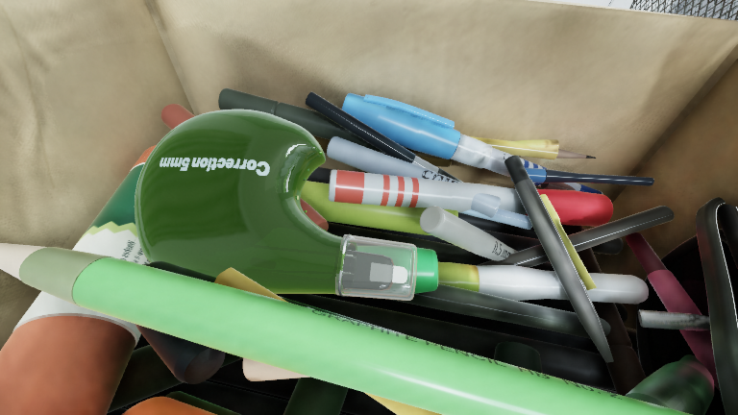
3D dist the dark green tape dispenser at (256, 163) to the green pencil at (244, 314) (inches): 1.6
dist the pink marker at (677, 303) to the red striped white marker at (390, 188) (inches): 3.6
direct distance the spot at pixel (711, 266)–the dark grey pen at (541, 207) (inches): 1.6
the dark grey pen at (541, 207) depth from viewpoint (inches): 4.0
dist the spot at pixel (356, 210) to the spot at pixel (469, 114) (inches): 2.6
